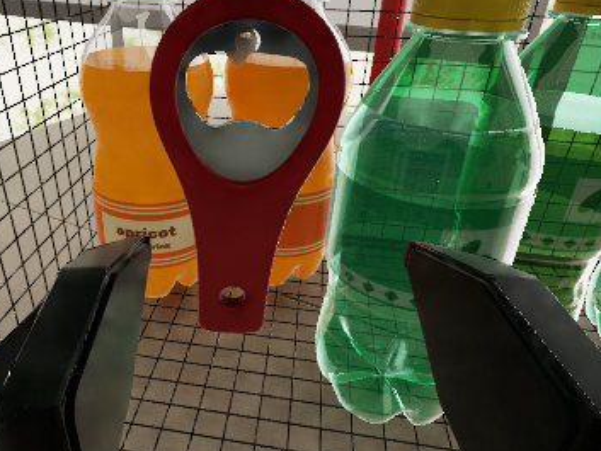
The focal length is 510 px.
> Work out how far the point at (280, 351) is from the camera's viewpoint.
25.5 centimetres.
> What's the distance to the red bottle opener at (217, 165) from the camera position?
12.9 centimetres.
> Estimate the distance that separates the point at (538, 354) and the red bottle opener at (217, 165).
8.6 centimetres.
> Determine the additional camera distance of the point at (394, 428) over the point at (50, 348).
16.6 centimetres.
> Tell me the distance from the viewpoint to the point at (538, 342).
6.9 centimetres.
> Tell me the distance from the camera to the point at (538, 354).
6.8 centimetres.
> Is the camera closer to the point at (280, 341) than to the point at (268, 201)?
No.
